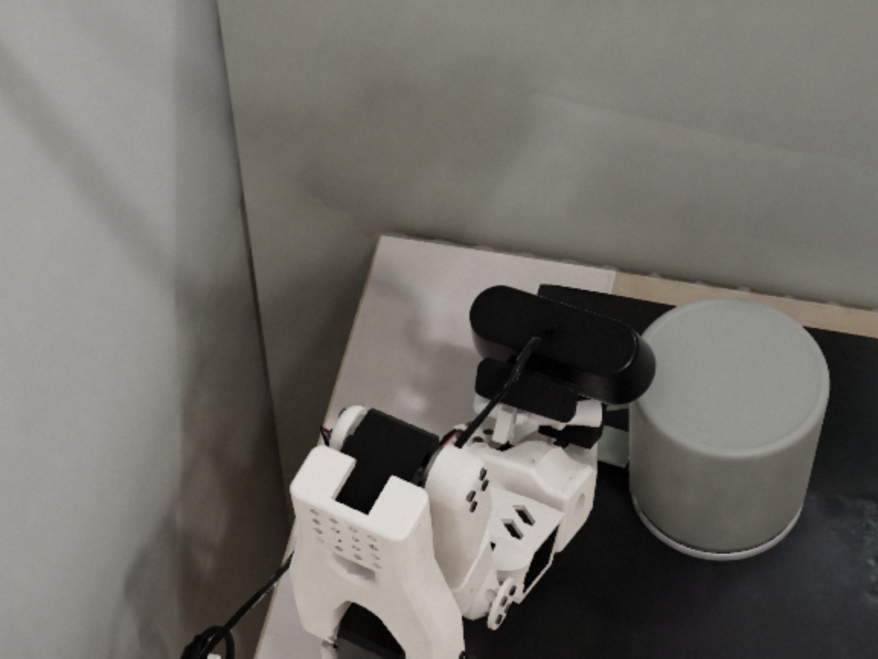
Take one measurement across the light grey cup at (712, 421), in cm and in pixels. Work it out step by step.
Physical span ≈ 12.9 cm
Edges: (680, 552), (743, 299)
Apparent span = √((743 - 680)² + (552 - 299)²) = 261 px
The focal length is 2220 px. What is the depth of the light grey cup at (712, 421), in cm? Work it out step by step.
Depth = focal length × physical span / apparent span = 2220 × 12.9 / 261 = 109.7 cm
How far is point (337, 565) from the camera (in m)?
0.871
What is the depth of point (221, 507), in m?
1.326
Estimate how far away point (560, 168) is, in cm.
114.4
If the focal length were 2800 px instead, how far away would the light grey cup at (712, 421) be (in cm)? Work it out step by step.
Depth = focal length × physical span / apparent span = 2800 × 12.9 / 261 = 138.4 cm
